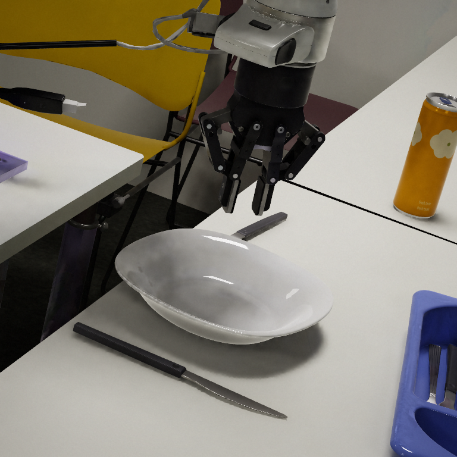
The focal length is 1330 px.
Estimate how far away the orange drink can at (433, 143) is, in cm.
171.4
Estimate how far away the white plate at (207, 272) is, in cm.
137.5
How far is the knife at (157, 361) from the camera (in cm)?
124.9
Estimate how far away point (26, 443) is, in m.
1.07
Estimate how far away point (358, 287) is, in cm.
149.5
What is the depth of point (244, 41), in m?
1.23
